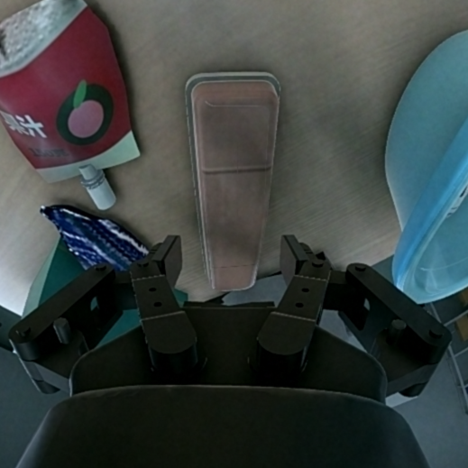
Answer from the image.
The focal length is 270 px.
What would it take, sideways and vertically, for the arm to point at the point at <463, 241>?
right 22.8cm / down 1.7cm
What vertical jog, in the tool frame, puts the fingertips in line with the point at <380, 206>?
up 1.0cm
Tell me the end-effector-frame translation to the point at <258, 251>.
right 2.0cm / down 1.6cm / forward 3.8cm
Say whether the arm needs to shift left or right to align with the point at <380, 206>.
right
